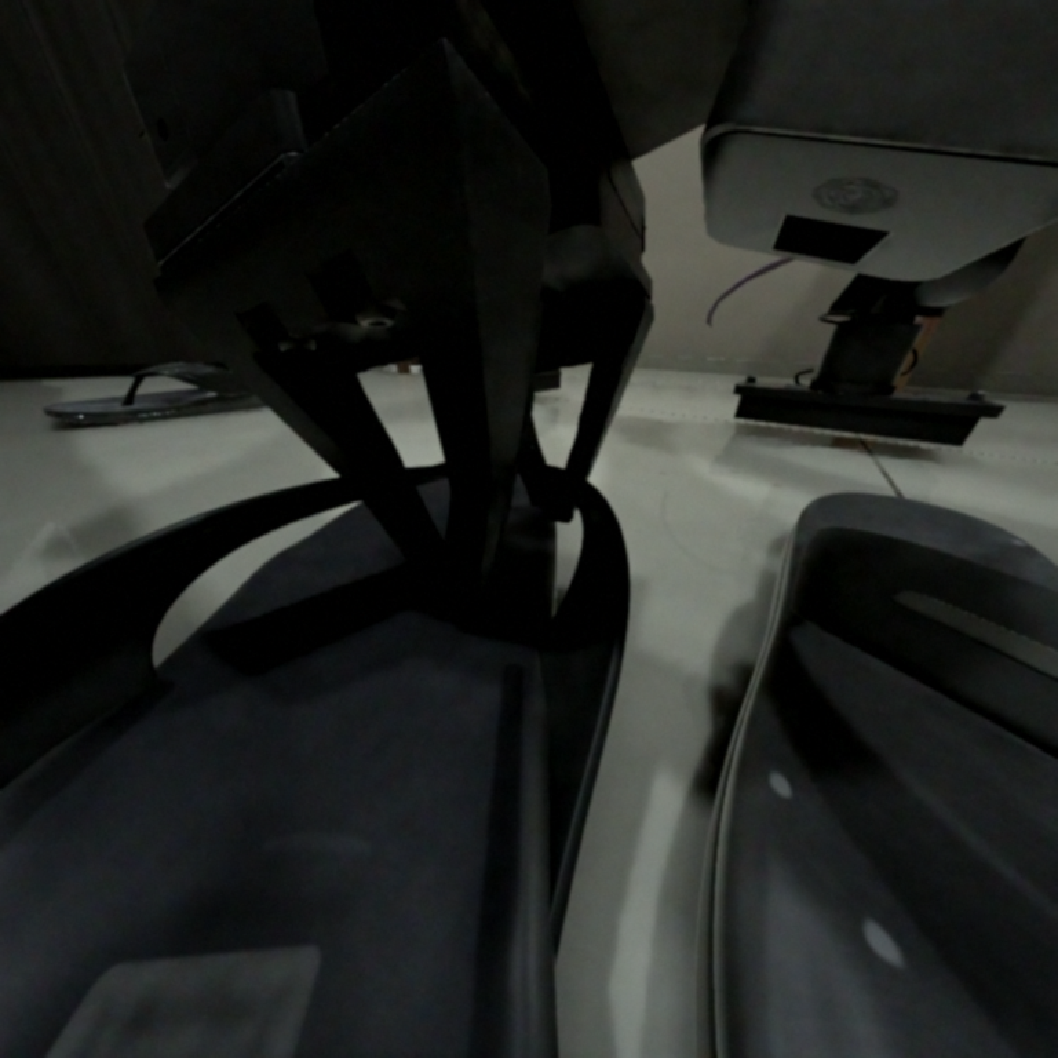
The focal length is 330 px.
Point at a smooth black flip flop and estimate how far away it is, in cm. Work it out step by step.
Position in the image: (210, 383)
Edges: (149, 369), (156, 421)
Apparent size = sqrt((156 - 149)**2 + (421 - 369)**2) = 52 px
Actual size ~ 5.4 cm
Distance = focal length * actual size / apparent size = 330 * 5.4 / 52 = 34.3 cm
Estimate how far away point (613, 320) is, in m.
0.11
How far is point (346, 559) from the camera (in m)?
0.12
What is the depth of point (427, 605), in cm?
10.2
